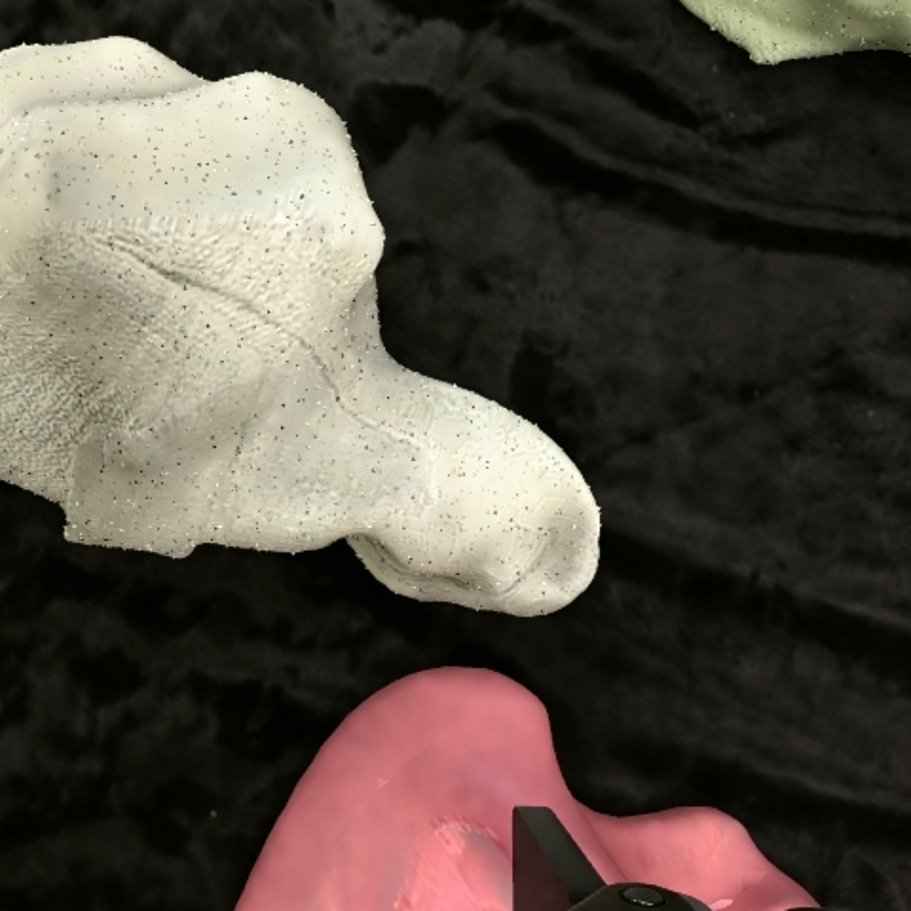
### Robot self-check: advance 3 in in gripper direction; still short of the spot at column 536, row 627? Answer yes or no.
Yes.

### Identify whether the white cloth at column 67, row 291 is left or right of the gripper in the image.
left

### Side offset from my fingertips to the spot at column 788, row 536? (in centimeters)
16.1 to the right

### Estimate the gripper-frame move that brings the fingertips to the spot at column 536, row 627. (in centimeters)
8.1 to the right, 2.0 up and 13.2 forward

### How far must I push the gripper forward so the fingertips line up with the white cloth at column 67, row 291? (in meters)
0.053

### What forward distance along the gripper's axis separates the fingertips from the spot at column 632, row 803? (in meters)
0.129

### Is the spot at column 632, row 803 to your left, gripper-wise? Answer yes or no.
No.

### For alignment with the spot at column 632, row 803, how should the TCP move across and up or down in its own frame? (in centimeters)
11.0 to the right and 3.4 down

